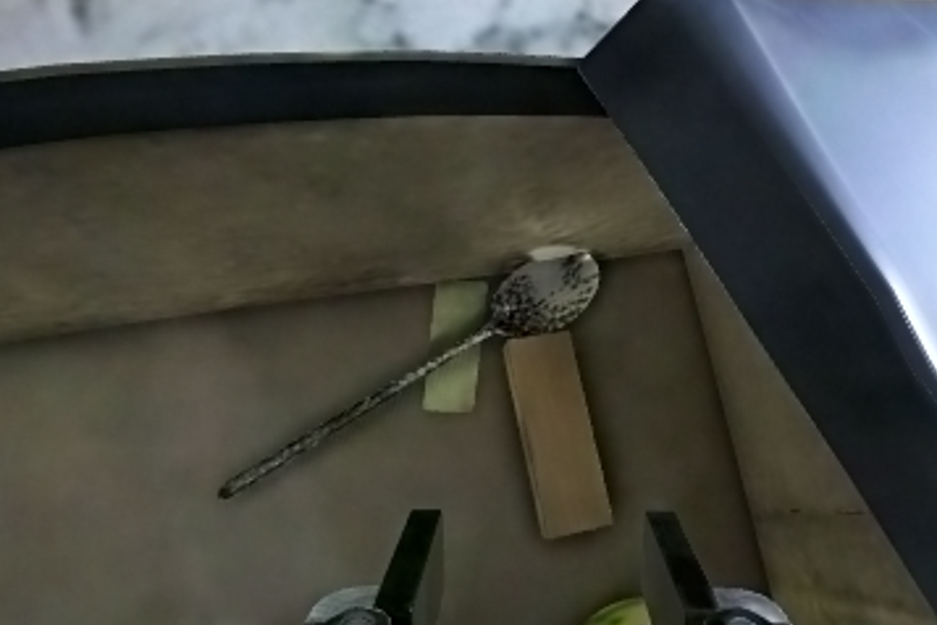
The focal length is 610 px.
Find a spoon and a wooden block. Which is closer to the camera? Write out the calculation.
Spoon: pixel (526, 311), depth ≈ 25.2 cm
Wooden block: pixel (544, 445), depth ≈ 22.7 cm
Comparison: 22.7 < 25.2
Closer: wooden block
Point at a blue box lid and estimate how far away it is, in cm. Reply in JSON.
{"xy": [862, 198], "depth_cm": 12.5}
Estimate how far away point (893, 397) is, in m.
0.120
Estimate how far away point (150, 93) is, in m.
0.137
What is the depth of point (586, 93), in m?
0.157
